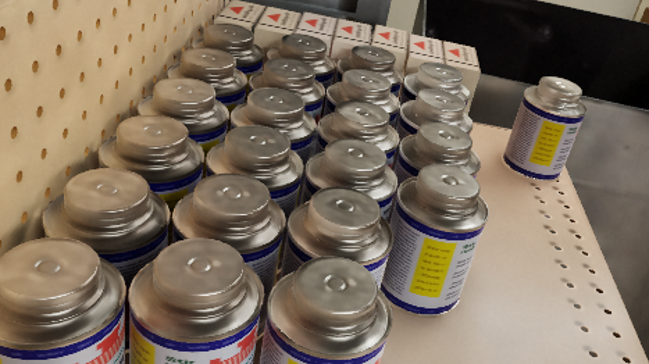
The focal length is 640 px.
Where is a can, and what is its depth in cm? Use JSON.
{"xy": [530, 135], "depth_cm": 66.3}
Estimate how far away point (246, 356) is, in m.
0.336
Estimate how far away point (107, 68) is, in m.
0.423
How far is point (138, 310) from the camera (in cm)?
31.4
